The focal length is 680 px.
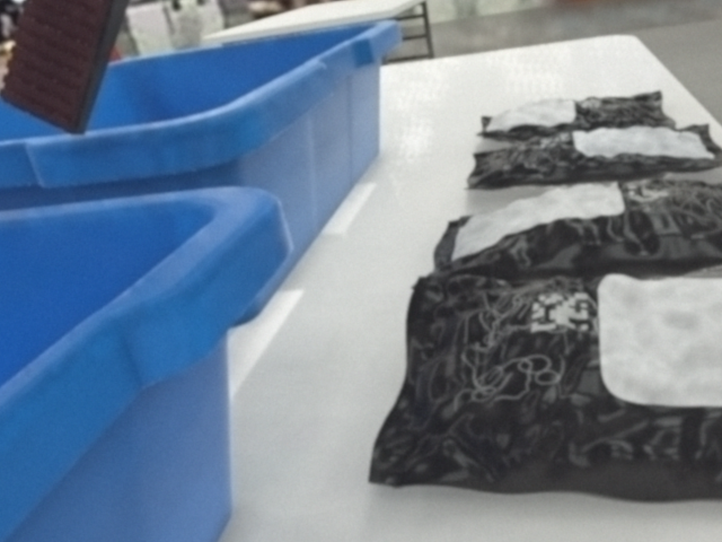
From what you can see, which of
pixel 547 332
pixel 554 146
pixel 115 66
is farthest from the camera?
pixel 115 66

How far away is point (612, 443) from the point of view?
15.3 centimetres

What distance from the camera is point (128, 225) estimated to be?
0.579ft

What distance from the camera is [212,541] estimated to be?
0.551 ft

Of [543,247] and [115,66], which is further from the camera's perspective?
[115,66]

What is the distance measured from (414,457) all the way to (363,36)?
289 millimetres

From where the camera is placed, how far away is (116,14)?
18.8cm

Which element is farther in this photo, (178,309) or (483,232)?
(483,232)

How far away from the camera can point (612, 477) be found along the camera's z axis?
5.98 inches

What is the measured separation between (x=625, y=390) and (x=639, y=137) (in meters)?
0.23

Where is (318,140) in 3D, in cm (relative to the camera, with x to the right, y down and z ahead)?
(-2.1, -6.6, 34.8)

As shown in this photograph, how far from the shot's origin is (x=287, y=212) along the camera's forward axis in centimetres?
30.9

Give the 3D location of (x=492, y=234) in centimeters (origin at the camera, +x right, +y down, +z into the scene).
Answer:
(5.2, -1.5, 26.6)

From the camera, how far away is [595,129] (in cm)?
42.4

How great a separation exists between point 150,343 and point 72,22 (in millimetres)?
112

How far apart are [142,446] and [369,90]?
0.35m

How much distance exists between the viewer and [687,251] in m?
0.22

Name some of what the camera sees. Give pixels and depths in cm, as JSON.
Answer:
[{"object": "black packet", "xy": [518, 413], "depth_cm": 16.4}]
